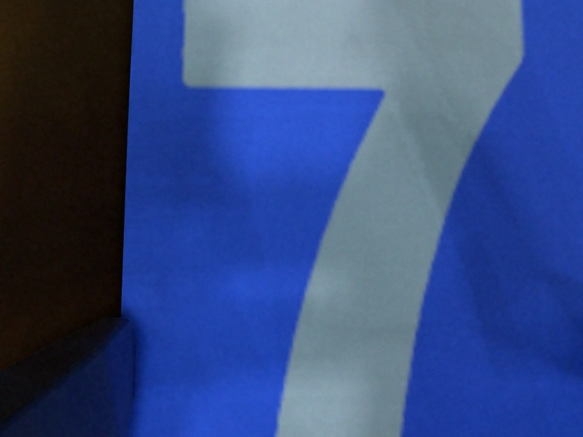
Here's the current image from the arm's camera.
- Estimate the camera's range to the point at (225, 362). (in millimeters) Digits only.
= 109
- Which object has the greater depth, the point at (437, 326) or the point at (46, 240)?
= point at (46, 240)
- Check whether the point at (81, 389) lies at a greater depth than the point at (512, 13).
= Nope
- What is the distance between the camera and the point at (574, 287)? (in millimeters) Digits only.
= 110
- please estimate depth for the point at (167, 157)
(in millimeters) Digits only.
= 115
